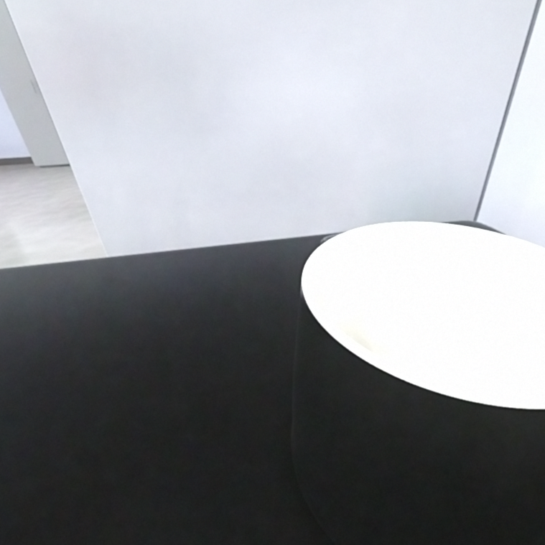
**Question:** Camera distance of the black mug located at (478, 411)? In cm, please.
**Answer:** 5.2 centimetres

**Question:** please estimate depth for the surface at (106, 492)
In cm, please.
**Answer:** 13.0 centimetres

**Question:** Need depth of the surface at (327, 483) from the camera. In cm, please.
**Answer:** 8.9 centimetres

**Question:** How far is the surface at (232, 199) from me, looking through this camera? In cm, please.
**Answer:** 31.3 centimetres

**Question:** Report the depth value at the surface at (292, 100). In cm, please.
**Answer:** 27.1 centimetres

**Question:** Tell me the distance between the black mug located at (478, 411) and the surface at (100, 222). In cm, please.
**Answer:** 34.1 centimetres

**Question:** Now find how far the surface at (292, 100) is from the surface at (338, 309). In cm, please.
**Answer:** 21.8 centimetres

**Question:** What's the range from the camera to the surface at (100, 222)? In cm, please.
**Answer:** 31.6 centimetres

